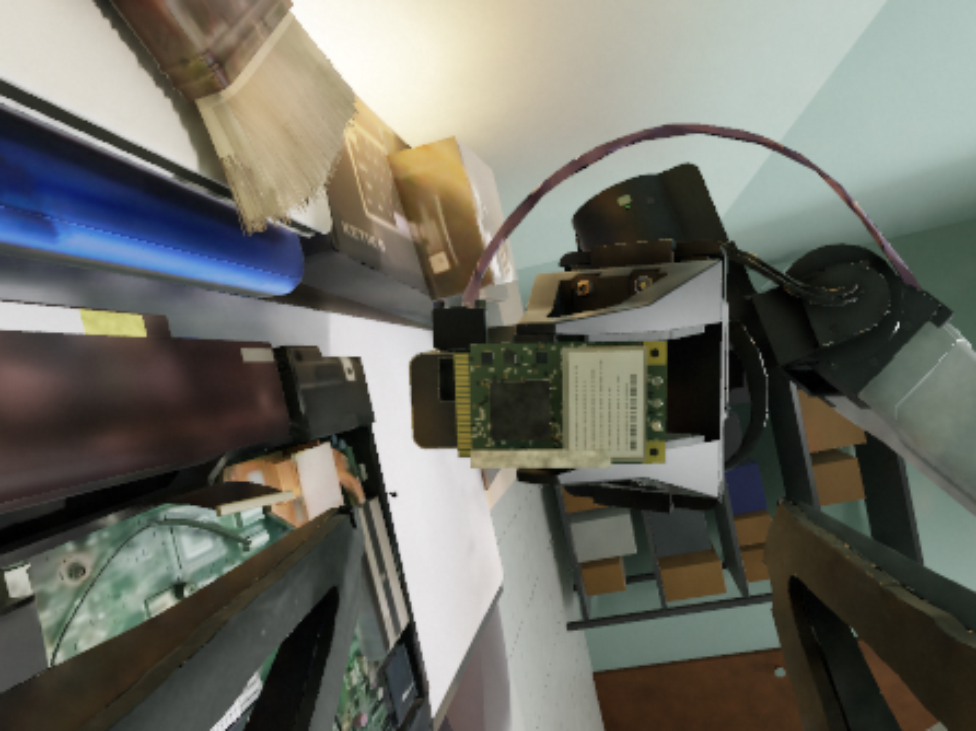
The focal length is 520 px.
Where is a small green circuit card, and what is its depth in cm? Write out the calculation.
Position in the image: (539, 388)
Edge pixels: (455, 404), (665, 404)
Size in the image = 665 - 455 = 210 px
Actual size ≈ 5.0 cm
Depth = focal length · actual size / size in the image = 520 · 5.0 / 210 = 12.4 cm
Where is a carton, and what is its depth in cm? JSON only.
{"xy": [427, 195], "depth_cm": 39.5}
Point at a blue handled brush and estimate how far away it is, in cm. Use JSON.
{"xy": [248, 18], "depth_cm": 18.2}
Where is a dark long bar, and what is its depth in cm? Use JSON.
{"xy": [49, 416], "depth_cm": 13.5}
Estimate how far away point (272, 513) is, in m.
0.221
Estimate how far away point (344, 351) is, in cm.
35.1
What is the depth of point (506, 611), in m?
1.594
